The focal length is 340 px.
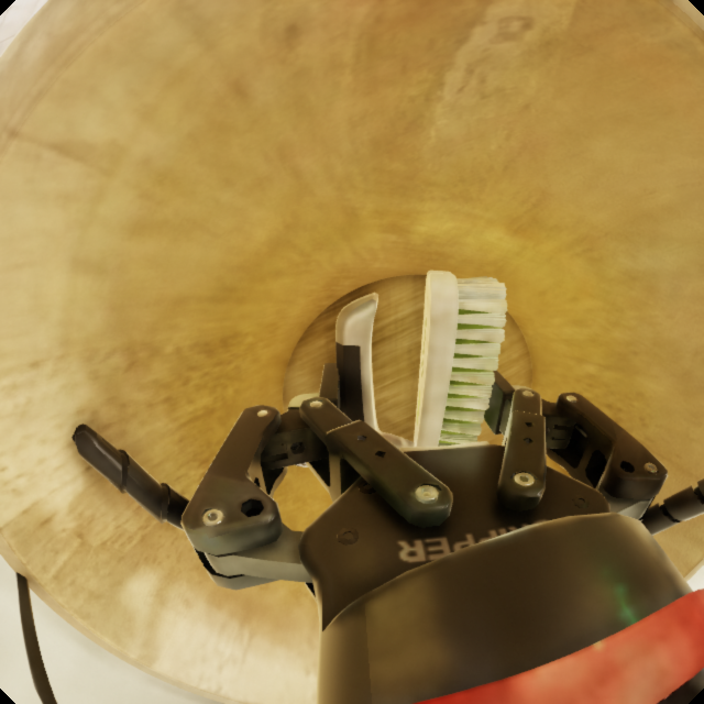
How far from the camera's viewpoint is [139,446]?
0.347ft

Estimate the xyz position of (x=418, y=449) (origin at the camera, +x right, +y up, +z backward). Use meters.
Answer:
(0.020, -0.029, -0.097)

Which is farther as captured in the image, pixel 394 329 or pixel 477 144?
pixel 394 329

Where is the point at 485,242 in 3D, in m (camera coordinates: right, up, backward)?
(0.056, 0.046, -0.128)

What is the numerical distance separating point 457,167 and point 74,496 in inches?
6.31

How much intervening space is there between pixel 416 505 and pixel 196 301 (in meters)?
0.09

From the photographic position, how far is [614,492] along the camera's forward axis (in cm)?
7.2

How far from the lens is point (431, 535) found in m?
0.07

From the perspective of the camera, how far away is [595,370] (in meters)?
0.15

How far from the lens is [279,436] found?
11.0 cm

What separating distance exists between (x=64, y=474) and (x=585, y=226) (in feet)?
0.64

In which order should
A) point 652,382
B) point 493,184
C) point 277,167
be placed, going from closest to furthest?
point 277,167, point 493,184, point 652,382

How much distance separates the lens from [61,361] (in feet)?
0.20

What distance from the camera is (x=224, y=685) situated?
3.92 inches

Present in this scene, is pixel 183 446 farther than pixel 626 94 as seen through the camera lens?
Yes

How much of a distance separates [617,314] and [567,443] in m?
0.07

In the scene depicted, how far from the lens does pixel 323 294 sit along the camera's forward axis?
0.15 m
